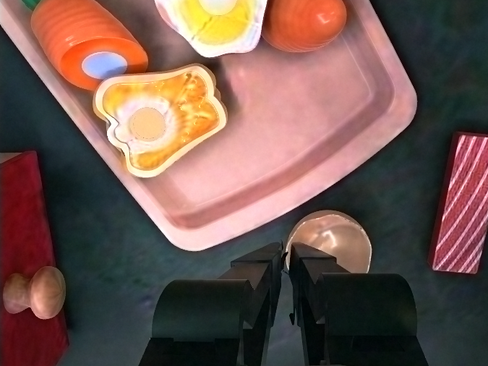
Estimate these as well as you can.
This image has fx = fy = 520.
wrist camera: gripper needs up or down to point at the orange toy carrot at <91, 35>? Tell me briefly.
Go up to aim at the orange toy carrot at <91, 35>.
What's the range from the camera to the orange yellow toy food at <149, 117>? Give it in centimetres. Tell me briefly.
Roughly 23.9 centimeters from the viewpoint.
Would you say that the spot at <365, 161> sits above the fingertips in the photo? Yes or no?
Yes.
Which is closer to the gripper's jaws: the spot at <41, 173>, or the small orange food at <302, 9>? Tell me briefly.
The small orange food at <302, 9> is the nearer one.
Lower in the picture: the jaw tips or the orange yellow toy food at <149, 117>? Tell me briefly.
In the picture, the jaw tips appear lower than the orange yellow toy food at <149, 117>.
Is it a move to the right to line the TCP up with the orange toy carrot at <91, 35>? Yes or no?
No.
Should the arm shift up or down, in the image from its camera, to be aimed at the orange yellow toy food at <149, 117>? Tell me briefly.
Up, toward the orange yellow toy food at <149, 117>.
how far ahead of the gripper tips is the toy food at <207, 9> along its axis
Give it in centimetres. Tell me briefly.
Around 6.3 centimeters to go.
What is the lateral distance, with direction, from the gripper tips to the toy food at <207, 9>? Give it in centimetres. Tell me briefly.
3.4 centimeters to the left, approximately.
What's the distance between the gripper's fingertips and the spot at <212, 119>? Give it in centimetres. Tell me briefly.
Roughly 8.9 centimeters.
